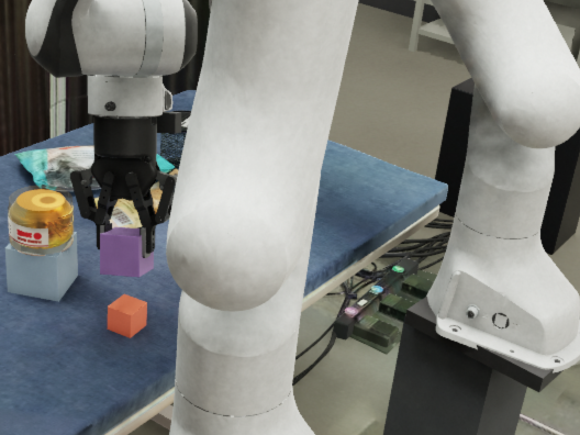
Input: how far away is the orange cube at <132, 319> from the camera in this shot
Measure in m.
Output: ~1.23 meters
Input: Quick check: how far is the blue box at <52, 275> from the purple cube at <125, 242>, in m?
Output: ~0.14 meters
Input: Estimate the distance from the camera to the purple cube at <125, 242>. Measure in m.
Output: ~1.21 meters
